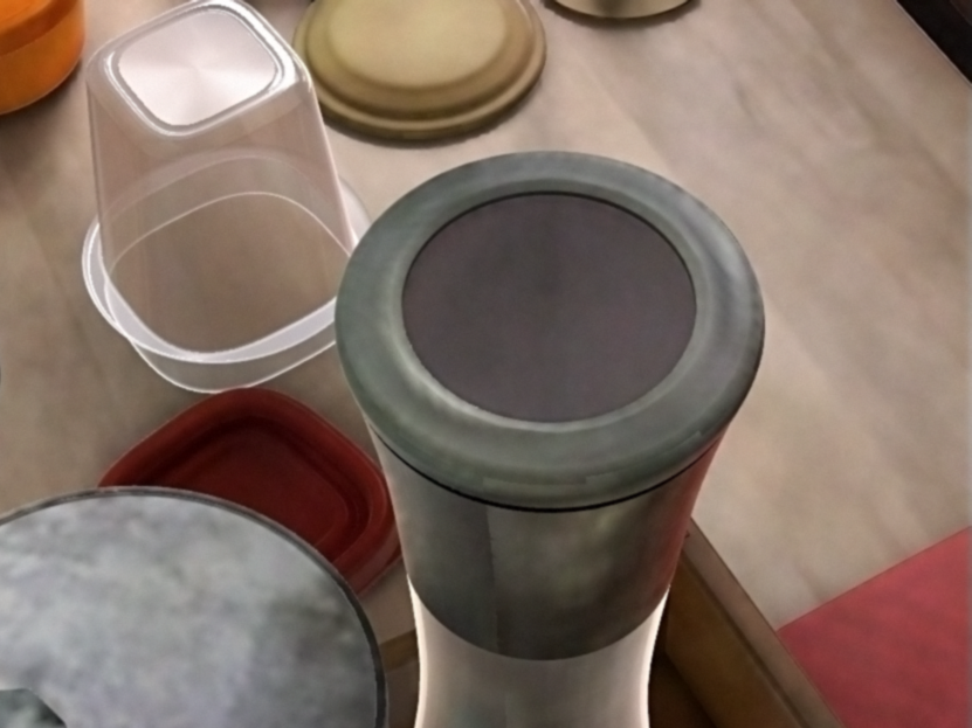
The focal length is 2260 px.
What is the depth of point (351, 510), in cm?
55.1
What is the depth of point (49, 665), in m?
0.357
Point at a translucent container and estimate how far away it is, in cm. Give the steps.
Position in the image: (211, 104)
Opposite edges: (133, 27), (279, 373)
Size in the image = sqrt((279 - 133)**2 + (373 - 27)**2) = 376 px
True size ~ 9.7 cm
Distance from the camera = focal length * true size / size in the image = 2260 * 9.7 / 376 = 58.3 cm
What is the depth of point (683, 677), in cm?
51.2
